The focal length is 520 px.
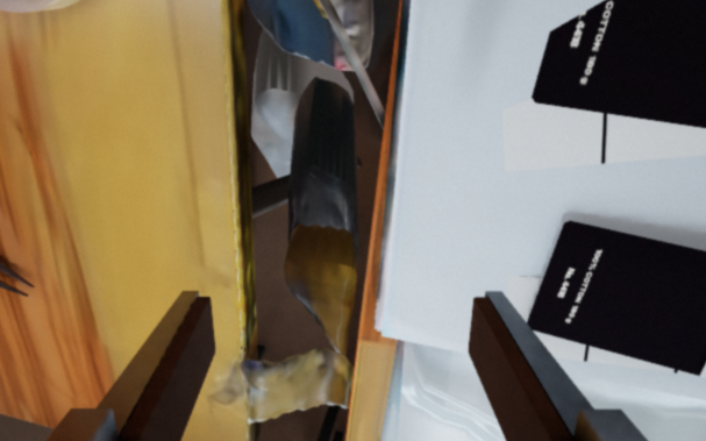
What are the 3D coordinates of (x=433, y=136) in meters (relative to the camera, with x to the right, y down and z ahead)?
(0.028, -0.029, 0.183)

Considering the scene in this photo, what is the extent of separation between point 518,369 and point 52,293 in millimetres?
302

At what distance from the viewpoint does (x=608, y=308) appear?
192 millimetres

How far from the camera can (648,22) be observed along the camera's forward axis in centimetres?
15.5

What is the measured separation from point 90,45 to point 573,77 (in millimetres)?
201

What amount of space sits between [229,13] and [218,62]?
2.0cm

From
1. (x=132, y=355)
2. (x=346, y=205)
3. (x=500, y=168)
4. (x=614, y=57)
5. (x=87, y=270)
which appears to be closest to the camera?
(x=614, y=57)

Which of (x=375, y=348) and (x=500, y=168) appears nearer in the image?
(x=500, y=168)

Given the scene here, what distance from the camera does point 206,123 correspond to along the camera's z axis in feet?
0.775

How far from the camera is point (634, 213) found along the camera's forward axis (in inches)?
7.12

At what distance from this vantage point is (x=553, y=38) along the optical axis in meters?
0.162

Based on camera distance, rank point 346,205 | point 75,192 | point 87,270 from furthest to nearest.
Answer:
1. point 346,205
2. point 87,270
3. point 75,192

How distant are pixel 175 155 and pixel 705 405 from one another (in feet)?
0.878

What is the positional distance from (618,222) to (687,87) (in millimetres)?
48

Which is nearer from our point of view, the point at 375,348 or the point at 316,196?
the point at 375,348

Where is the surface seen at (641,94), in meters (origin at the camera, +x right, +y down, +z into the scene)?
(0.088, -0.038, 0.163)

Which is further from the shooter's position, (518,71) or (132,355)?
(132,355)

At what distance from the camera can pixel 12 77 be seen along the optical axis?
247mm

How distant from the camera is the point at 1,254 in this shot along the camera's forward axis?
30.1 centimetres

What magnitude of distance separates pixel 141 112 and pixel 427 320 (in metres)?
0.162

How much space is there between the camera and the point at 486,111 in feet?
0.575

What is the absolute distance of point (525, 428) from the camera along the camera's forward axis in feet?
0.281

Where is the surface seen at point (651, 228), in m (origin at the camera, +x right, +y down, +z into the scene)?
(0.103, 0.003, 0.182)
